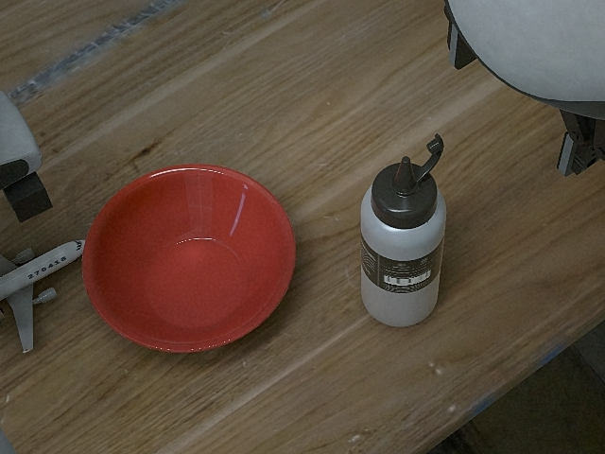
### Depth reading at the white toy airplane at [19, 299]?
about 100.7 cm

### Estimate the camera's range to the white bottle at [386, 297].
about 94.8 cm

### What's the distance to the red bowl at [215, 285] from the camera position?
about 101.1 cm

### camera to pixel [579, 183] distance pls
about 105.1 cm

